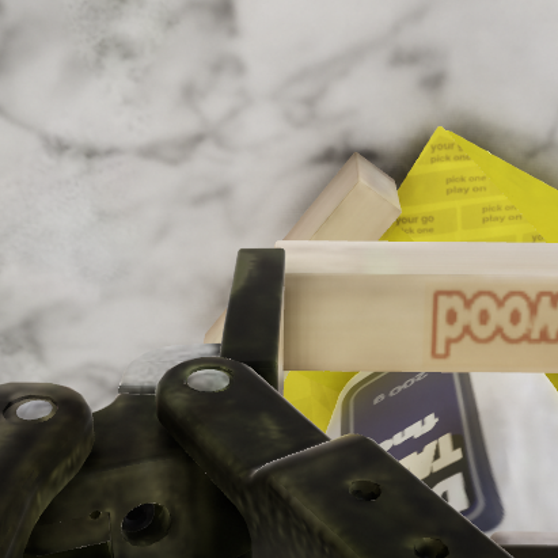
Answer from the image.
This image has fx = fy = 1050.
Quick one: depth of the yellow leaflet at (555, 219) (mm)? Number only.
297
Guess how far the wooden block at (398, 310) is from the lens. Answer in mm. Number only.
151
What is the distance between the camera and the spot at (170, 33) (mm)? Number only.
284
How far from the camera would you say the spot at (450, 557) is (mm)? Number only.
83
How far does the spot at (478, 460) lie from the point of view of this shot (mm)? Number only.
243
